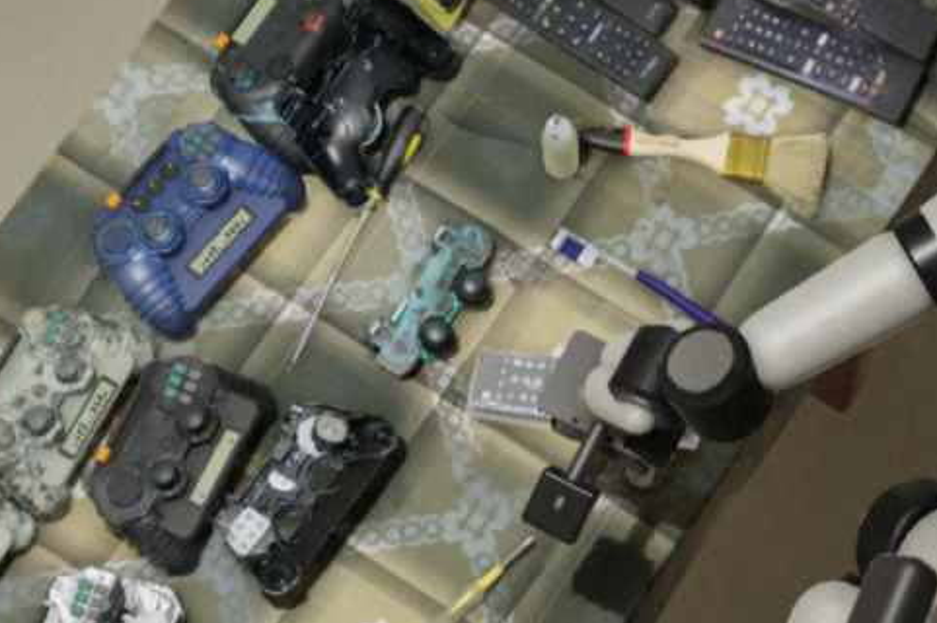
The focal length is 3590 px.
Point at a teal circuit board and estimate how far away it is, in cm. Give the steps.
Position in the image: (435, 333)
Edge pixels: (390, 371), (484, 231)
Size in pixels = √((484 − 390)² + (371 − 231)²) = 169 px
True size ≈ 13.0 cm
Distance = focal length × true size / size in pixels = 3590 × 13.0 / 169 = 276.2 cm
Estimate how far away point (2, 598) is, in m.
2.652
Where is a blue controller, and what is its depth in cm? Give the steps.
Position in the image: (156, 222)
Edge pixels: (122, 295), (257, 144)
Size in pixels = √((257 − 122)² + (295 − 144)²) = 203 px
True size ≈ 15.4 cm
Distance = focal length × true size / size in pixels = 3590 × 15.4 / 203 = 272.3 cm
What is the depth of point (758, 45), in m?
2.751
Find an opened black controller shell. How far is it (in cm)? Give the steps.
Position in the image: (244, 522)
Edge pixels: (241, 562), (352, 410)
Size in pixels = √((352 − 241)² + (562 − 410)²) = 188 px
True size ≈ 14.1 cm
Distance = focal length × true size / size in pixels = 3590 × 14.1 / 188 = 269.2 cm
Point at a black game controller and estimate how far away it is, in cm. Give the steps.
Position in the image: (172, 402)
Edge pixels: (128, 539), (220, 366)
Size in pixels = √((220 − 128)² + (539 − 366)²) = 196 px
True size ≈ 14.7 cm
Distance = focal length × true size / size in pixels = 3590 × 14.7 / 196 = 269.2 cm
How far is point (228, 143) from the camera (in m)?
2.718
